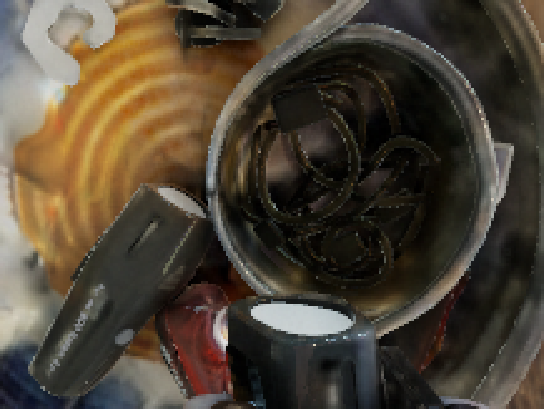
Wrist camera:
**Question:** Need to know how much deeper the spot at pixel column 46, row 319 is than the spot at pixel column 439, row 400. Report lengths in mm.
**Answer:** 113

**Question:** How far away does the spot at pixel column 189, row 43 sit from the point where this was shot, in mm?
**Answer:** 223

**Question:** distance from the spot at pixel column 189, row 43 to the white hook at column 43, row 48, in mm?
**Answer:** 59

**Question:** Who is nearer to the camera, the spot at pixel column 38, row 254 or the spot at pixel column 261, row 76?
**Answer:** spot at pixel column 261, row 76

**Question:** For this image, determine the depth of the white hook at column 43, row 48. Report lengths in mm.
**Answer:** 222

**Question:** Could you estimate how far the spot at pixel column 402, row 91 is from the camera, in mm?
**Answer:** 230

